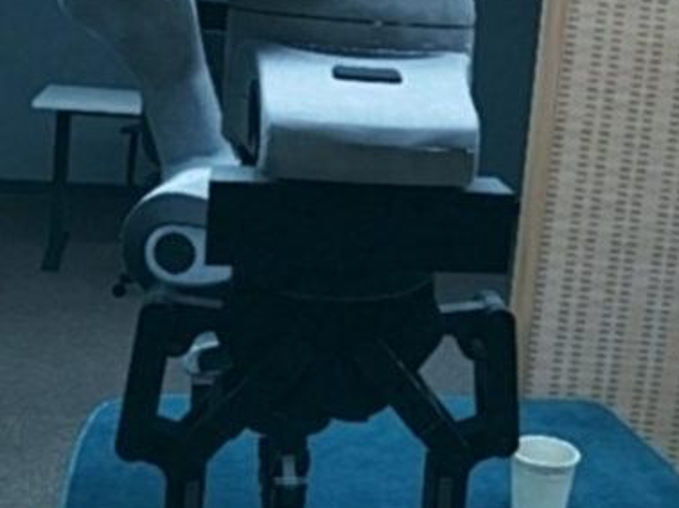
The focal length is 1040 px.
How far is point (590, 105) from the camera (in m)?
1.45
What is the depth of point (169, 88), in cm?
88.5
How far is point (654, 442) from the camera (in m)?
1.50
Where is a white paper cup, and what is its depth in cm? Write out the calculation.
Pixel: (534, 501)
Edge pixels: (512, 480), (567, 495)
Span in the image = sqrt((567 - 512)**2 + (495 - 480)**2) = 57 px
True span ~ 5.9 cm
Distance = focal length * true span / span in the image = 1040 * 5.9 / 57 = 107.6 cm
